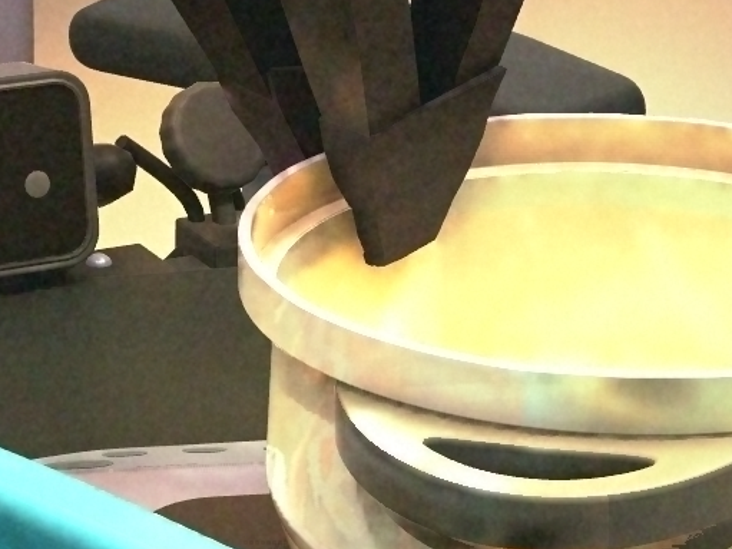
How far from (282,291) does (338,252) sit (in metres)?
0.060

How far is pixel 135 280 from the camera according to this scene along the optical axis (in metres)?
0.708

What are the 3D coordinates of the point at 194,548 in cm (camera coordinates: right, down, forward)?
(-1.5, 2.4, 26.5)

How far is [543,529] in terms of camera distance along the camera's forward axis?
0.387 m

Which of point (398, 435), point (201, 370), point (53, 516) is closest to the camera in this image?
point (53, 516)

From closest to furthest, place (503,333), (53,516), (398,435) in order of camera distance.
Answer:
(53,516) → (398,435) → (503,333)

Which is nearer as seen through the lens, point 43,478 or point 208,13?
point 43,478

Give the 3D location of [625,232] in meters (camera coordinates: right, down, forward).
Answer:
(0.043, -0.007, 0.506)

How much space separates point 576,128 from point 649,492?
126mm

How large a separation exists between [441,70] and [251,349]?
0.676 ft

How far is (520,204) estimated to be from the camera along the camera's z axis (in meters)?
0.503

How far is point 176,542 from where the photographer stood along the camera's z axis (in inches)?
10.46

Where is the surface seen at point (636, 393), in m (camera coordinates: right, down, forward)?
(0.036, 0.016, 0.399)

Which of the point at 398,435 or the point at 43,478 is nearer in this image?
the point at 43,478

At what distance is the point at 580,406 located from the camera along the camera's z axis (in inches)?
15.77

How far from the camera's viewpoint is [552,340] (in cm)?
51.2

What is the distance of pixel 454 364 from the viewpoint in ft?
1.326

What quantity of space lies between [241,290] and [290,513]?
3.4cm

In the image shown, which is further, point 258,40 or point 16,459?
point 258,40

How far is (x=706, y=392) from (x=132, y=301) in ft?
1.026

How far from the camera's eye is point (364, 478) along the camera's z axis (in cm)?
40.5

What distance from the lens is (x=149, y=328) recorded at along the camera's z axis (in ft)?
2.233

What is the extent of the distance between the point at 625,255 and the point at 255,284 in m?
0.094
